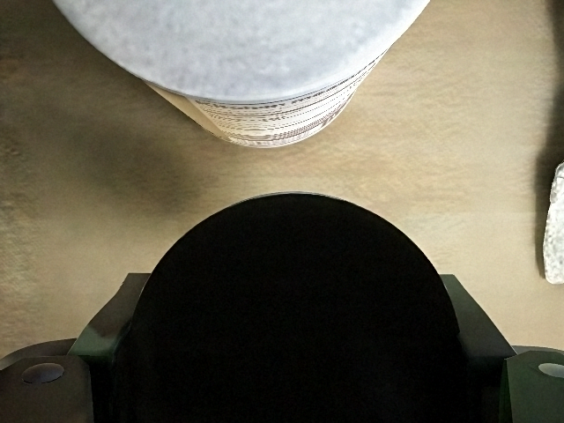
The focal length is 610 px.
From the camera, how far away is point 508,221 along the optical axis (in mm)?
255

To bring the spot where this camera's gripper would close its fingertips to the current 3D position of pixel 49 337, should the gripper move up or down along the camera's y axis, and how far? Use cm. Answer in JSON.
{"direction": "down", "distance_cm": 3.1}

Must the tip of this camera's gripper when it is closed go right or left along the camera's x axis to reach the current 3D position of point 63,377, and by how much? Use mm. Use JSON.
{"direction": "left", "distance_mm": 28}

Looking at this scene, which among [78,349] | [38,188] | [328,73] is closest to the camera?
[78,349]

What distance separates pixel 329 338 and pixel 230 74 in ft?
0.17

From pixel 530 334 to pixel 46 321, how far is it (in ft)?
0.66

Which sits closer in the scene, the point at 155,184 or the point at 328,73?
the point at 328,73

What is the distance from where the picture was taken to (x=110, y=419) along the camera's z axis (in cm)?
8.3

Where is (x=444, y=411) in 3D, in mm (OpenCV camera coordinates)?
(24, 29, 90)

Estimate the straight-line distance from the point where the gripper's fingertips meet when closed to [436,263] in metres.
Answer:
0.15

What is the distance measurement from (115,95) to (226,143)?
0.05 meters

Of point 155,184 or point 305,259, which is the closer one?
point 305,259

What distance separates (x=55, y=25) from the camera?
25.1 centimetres

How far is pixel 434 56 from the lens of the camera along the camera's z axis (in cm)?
25.2

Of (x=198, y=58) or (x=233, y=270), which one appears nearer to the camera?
(x=233, y=270)

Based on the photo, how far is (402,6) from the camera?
0.11 m

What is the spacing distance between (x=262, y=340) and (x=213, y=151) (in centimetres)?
17.1

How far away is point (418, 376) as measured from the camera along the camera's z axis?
9.0 centimetres

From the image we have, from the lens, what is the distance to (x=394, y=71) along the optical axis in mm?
252

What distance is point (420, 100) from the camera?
253 mm

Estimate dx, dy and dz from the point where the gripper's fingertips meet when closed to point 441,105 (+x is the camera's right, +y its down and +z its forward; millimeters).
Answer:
(64, -65, 131)

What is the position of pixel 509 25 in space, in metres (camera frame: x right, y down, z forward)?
(0.093, -0.076, 0.252)

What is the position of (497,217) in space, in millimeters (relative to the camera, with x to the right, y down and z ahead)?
(89, 2, 255)

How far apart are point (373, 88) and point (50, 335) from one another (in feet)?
0.55

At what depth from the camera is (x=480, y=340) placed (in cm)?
8.7

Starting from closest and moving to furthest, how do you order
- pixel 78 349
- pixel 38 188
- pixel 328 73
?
pixel 78 349 → pixel 328 73 → pixel 38 188

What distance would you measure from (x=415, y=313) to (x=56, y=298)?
0.20 m
